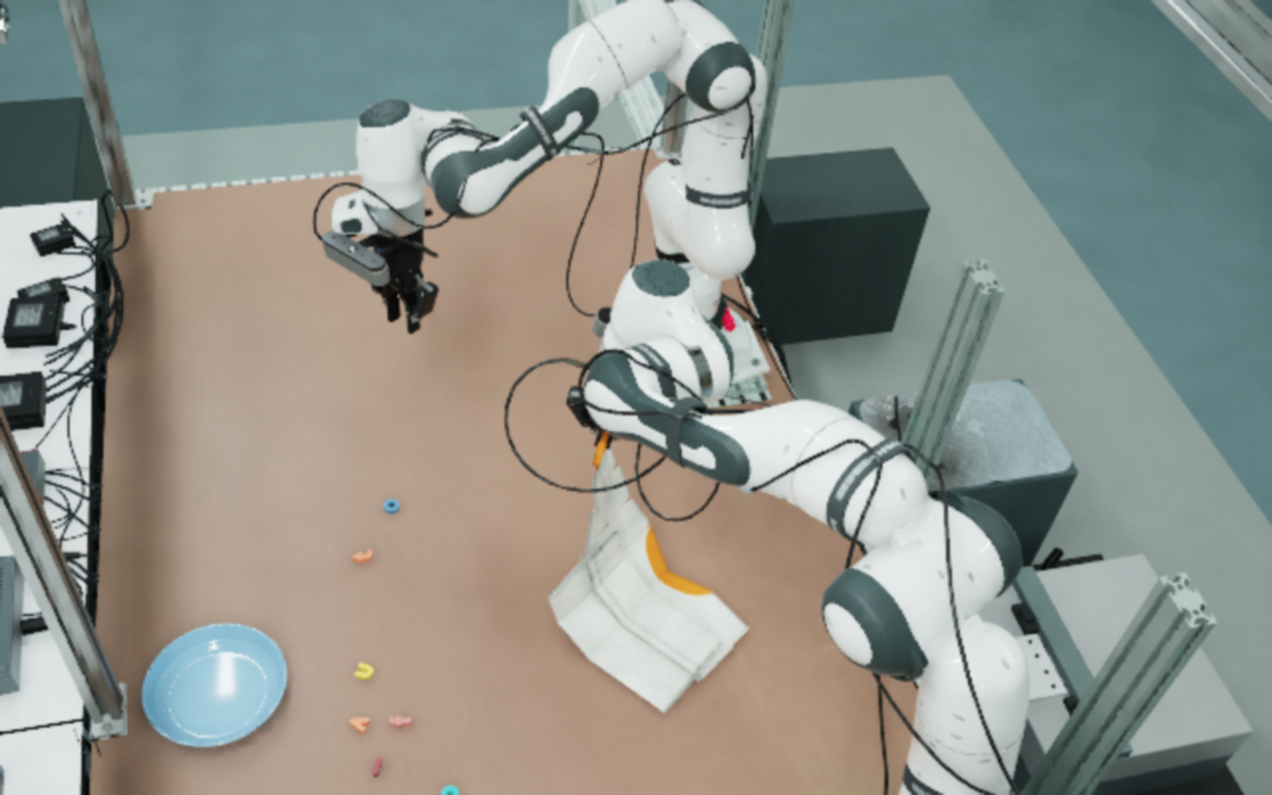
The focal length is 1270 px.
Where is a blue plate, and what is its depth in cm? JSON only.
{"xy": [215, 702], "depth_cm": 182.7}
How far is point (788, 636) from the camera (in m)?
1.98
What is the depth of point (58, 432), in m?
2.17
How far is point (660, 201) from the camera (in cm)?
211.3
